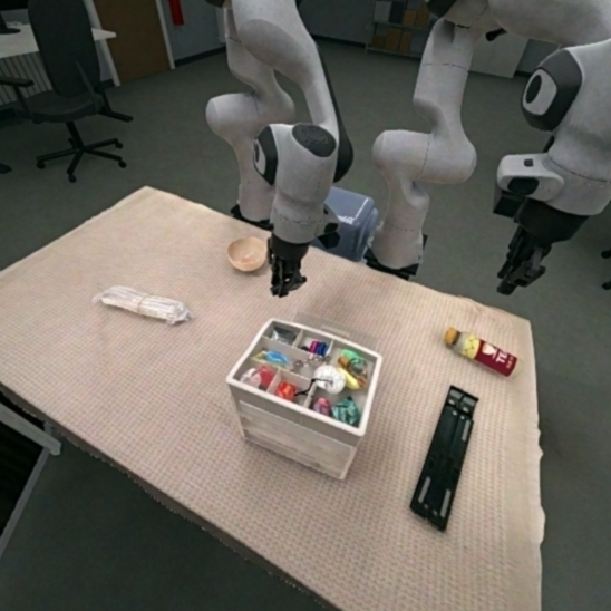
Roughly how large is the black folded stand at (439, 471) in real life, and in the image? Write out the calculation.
Physical size ≈ 26.9 cm
Opposite edges: (427, 519), (462, 389)
Apparent size = √((462 − 427)² + (519 − 389)²) = 135 px
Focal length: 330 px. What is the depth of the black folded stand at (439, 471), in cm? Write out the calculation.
Depth = focal length × physical size / apparent size = 330 × 26.9 / 135 = 65.8 cm
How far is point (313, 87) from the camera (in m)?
0.592
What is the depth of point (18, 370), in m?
0.704
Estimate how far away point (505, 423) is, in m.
0.703
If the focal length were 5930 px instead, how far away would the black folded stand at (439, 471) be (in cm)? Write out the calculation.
Depth = focal length × physical size / apparent size = 5930 × 26.9 / 135 = 1181.6 cm
